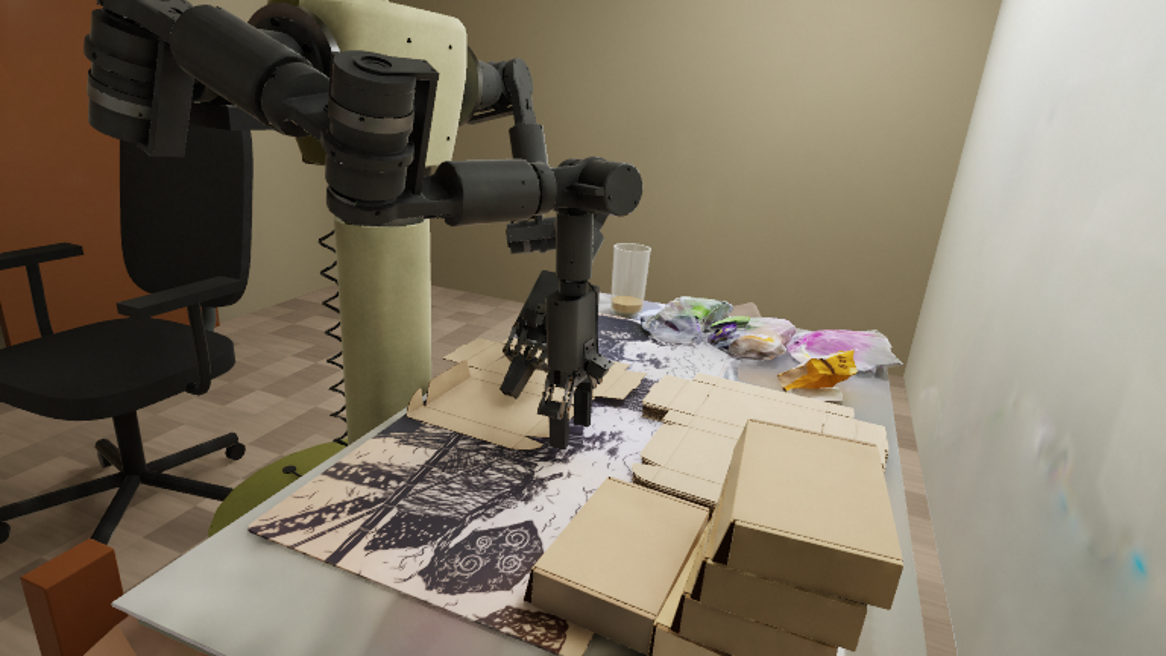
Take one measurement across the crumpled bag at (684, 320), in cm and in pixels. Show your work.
True size ~ 10.0 cm
Edge pixels: (682, 344), (688, 296)
Size in the image = sqrt((688 - 682)**2 + (344 - 296)**2) = 48 px
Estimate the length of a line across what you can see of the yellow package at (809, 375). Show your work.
True size ~ 12.8 cm
Edge pixels: (781, 384), (854, 363)
Size in the image = sqrt((854 - 781)**2 + (384 - 363)**2) = 76 px
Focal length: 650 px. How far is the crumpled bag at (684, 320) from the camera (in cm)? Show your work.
Distance from the camera = focal length * true size / size in the image = 650 * 10.0 / 48 = 135.4 cm
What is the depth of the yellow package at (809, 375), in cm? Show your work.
Distance from the camera = focal length * true size / size in the image = 650 * 12.8 / 76 = 109.5 cm
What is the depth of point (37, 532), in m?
1.711
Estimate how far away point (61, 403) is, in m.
1.422
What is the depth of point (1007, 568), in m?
1.339
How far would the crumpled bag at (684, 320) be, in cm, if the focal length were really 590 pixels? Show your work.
Distance from the camera = focal length * true size / size in the image = 590 * 10.0 / 48 = 122.9 cm
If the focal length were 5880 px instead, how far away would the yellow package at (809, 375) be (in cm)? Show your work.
Distance from the camera = focal length * true size / size in the image = 5880 * 12.8 / 76 = 990.3 cm
